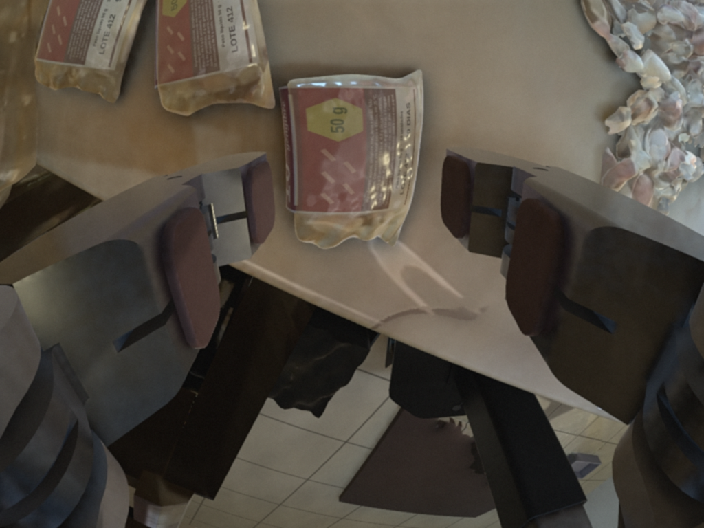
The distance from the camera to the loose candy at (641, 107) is 15.2 centimetres.
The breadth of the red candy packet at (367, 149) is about 6.6 centimetres.
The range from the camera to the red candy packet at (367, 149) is 15.4 centimetres.
